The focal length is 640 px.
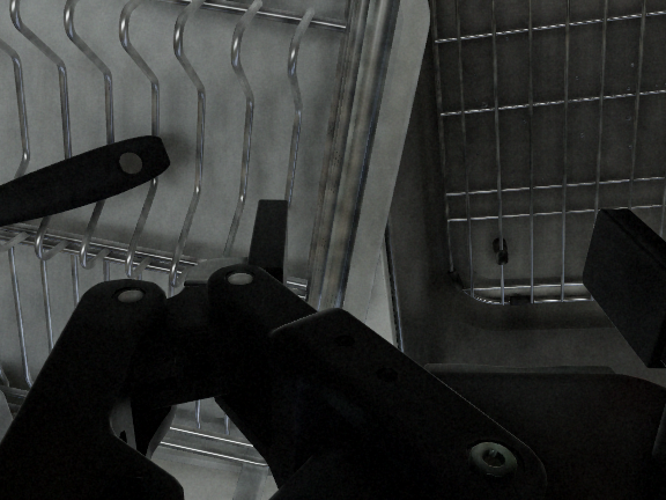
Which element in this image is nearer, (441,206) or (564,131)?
(564,131)

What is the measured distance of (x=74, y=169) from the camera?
302 mm

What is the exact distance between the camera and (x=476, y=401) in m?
0.091

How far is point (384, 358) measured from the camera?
0.287ft

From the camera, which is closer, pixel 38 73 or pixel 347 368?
pixel 347 368

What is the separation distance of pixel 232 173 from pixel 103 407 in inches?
10.85

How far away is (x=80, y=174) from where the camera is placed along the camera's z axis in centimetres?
30.3

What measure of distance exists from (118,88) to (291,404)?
0.282 m

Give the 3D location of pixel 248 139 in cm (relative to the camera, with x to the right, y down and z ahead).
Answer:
(-4.1, -5.4, 31.1)

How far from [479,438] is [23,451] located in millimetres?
54

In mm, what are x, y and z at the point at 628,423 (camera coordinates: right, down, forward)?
(40, 24, 88)

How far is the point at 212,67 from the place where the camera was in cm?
32.3

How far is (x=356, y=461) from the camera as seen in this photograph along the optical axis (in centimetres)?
8.0

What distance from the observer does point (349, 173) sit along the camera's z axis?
0.205m

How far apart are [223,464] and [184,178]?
0.219m

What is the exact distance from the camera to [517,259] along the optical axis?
62.7cm

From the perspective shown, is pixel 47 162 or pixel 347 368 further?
pixel 47 162
